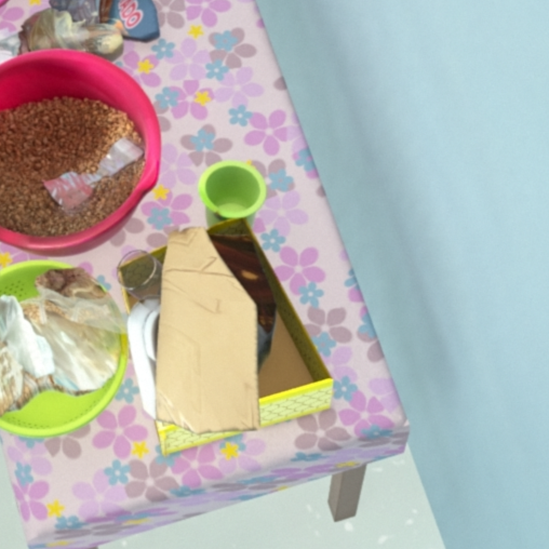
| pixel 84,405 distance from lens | 327 cm |
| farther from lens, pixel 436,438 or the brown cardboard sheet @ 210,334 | pixel 436,438 |
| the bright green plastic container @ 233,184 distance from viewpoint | 337 cm |
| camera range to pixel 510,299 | 282 cm |
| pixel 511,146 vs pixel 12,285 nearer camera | pixel 511,146 |
